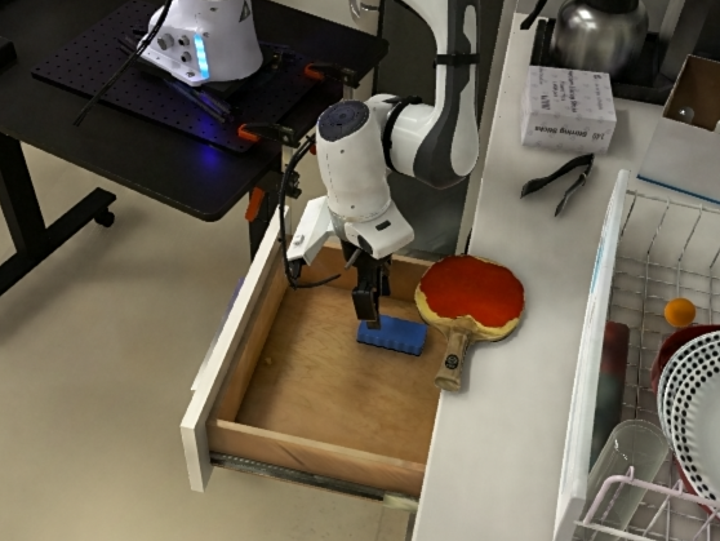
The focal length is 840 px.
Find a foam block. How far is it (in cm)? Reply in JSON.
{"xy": [398, 340], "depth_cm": 131.0}
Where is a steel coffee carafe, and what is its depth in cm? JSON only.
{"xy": [596, 31], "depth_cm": 147.2}
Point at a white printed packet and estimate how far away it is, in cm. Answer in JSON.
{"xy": [552, 115], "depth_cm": 137.5}
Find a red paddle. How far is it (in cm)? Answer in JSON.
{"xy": [460, 315], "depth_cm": 113.9}
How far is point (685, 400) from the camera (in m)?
0.945
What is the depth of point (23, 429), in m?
2.022
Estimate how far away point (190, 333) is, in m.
2.246
